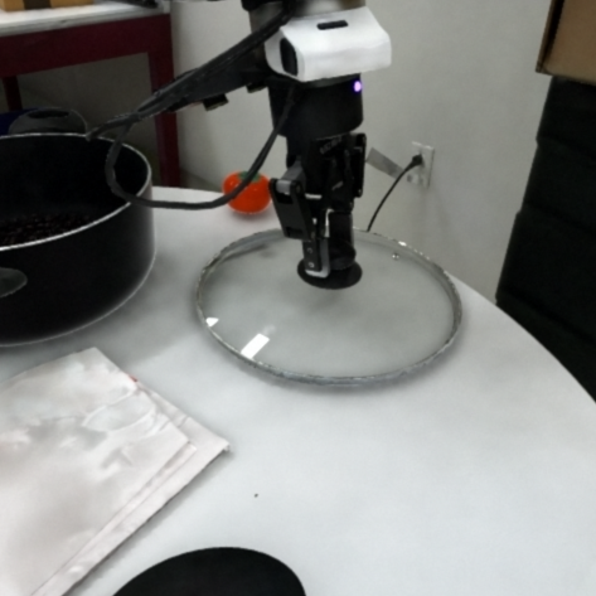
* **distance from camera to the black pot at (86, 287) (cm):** 48.9
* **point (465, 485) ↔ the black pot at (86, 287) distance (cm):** 32.3
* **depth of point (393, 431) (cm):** 44.5
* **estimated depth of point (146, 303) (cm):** 56.3
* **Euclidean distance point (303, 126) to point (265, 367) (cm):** 18.8
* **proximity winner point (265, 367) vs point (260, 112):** point (265, 367)
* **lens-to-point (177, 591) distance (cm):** 32.8
